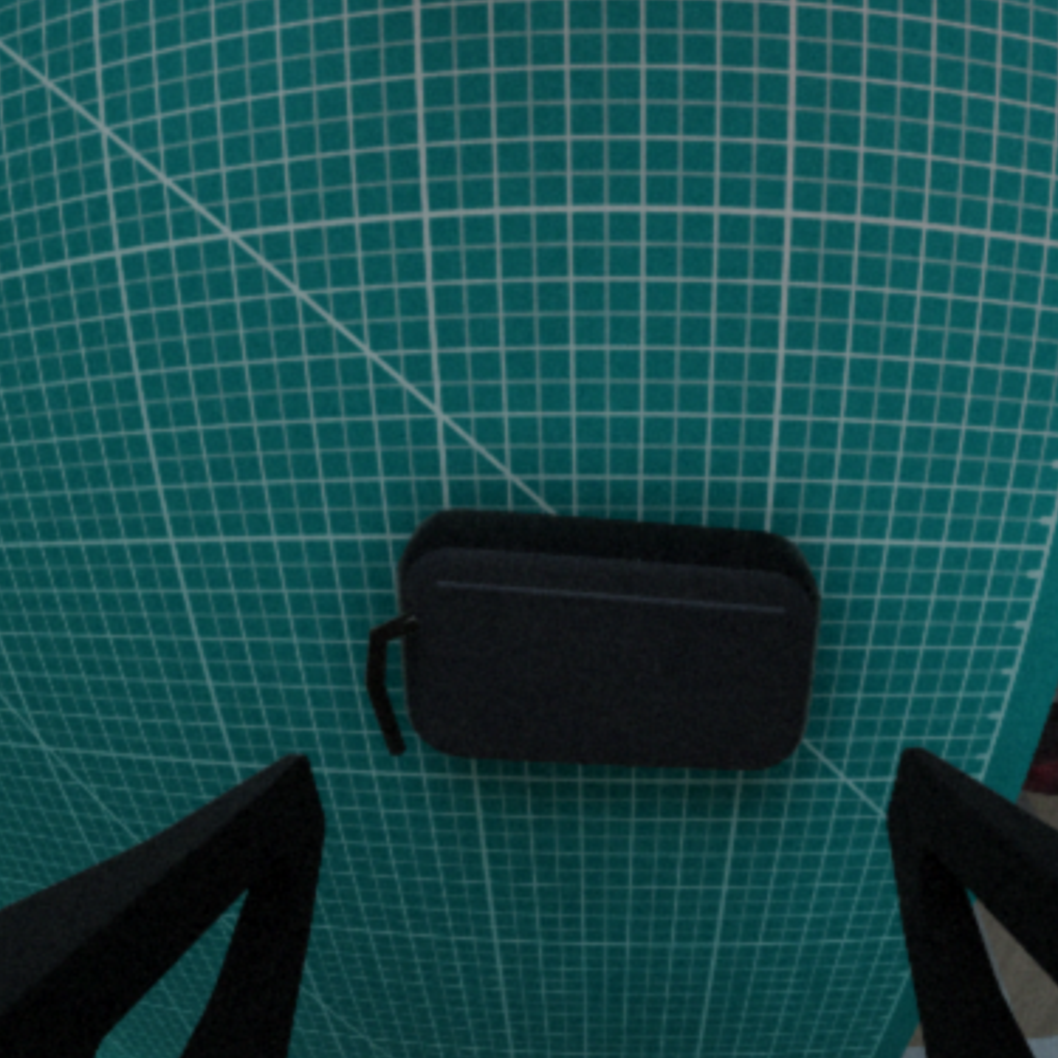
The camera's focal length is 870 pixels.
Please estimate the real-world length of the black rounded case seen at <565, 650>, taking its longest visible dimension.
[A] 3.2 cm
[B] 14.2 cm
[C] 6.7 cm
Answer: C
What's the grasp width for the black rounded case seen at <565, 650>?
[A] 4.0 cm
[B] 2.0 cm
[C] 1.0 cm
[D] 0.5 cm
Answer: A
